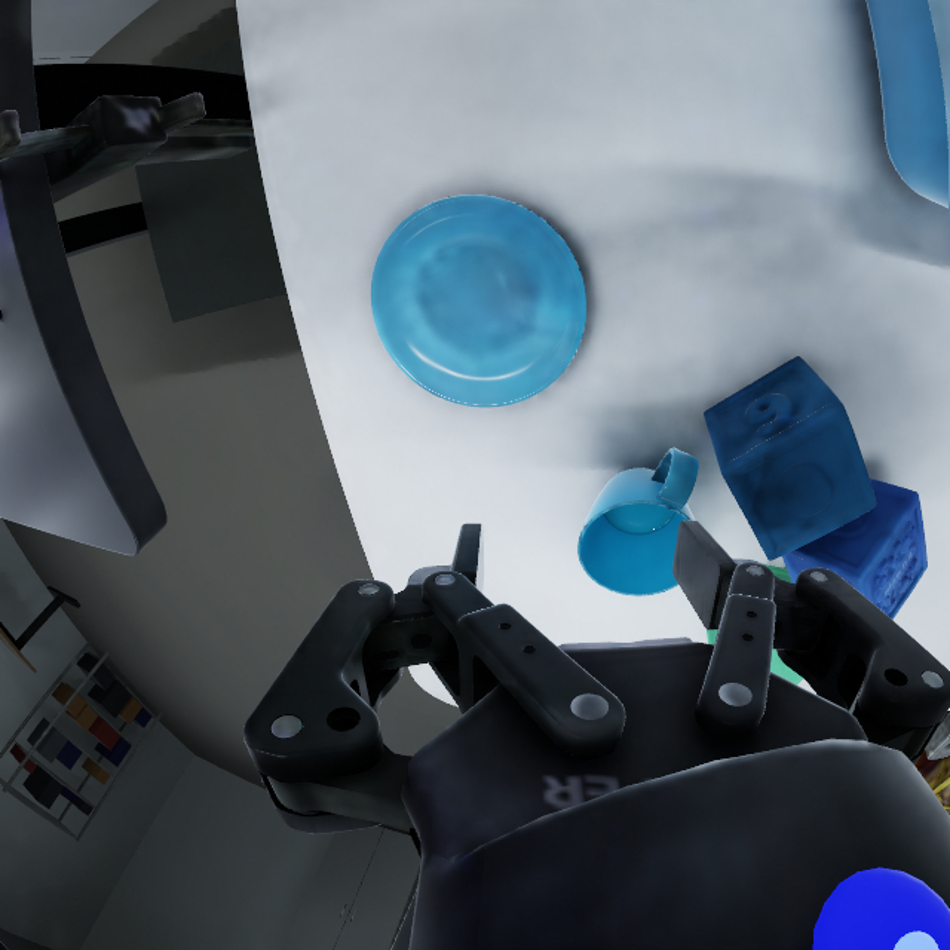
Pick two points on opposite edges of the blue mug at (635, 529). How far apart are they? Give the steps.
Real size ≈ 6.3 cm
Edge pixels: (620, 593), (651, 469)
Size in the image = √((651 − 620)² + (593 − 469)²) = 128 px
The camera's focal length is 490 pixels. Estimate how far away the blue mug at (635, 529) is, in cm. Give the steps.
Distance = focal length × real size ÷ size in the image = 490 × 6.3 ÷ 128 = 24.1 cm
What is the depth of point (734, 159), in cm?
14.5
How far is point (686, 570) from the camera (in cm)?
14.8
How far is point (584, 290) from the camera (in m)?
0.18
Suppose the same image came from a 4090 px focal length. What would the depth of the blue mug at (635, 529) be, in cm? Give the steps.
Distance = focal length × real size ÷ size in the image = 4090 × 6.3 ÷ 128 = 201.3 cm
